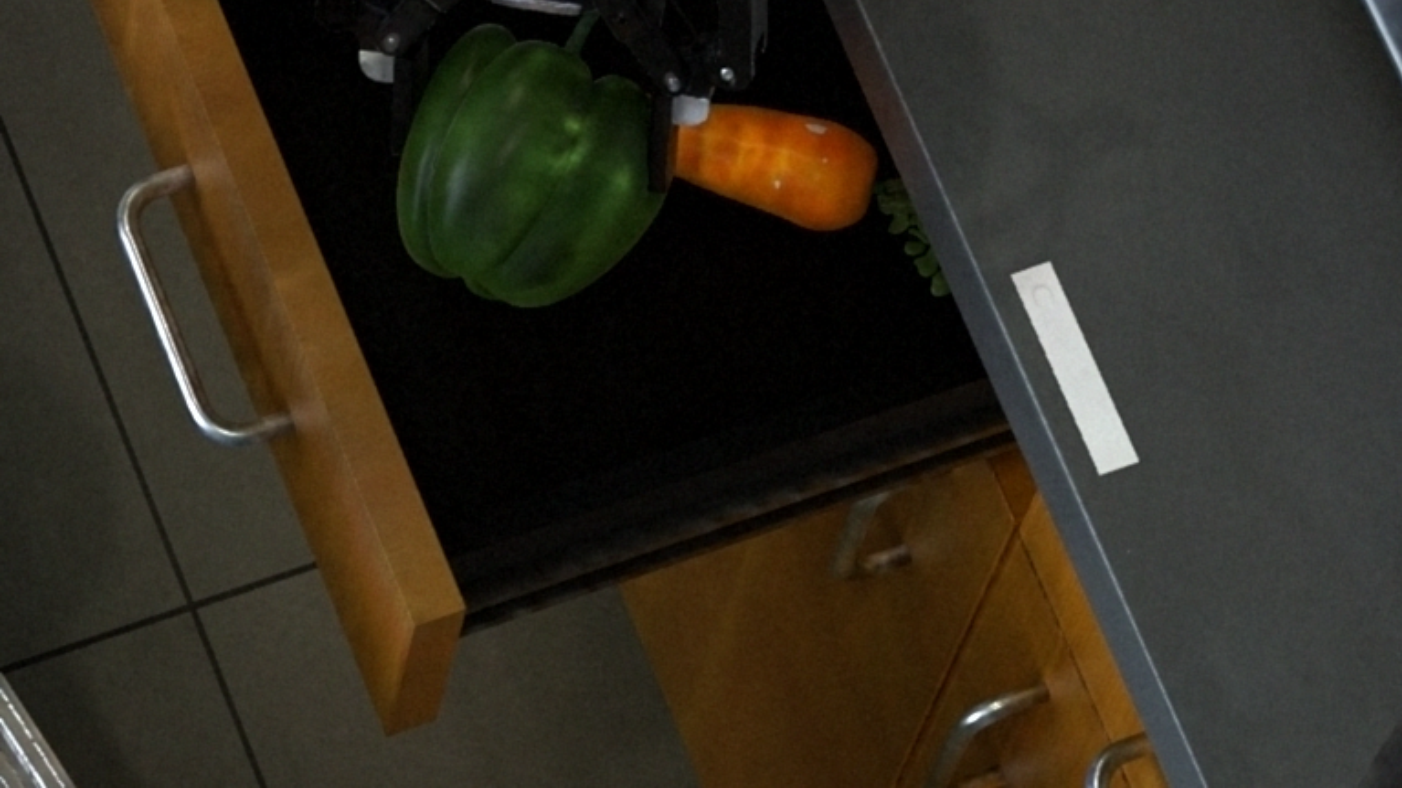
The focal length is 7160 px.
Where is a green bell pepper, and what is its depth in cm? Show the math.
Pixel: (510, 205)
Edges: (509, 31), (545, 304)
Size in pixels = sqrt((545 - 509)^2 + (304 - 31)^2) = 275 px
Actual size ≈ 9.1 cm
Distance from the camera = focal length * actual size / size in pixels = 7160 * 9.1 / 275 = 236.9 cm
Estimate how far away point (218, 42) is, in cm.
241.4
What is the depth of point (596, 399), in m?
2.469
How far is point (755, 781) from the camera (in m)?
2.988
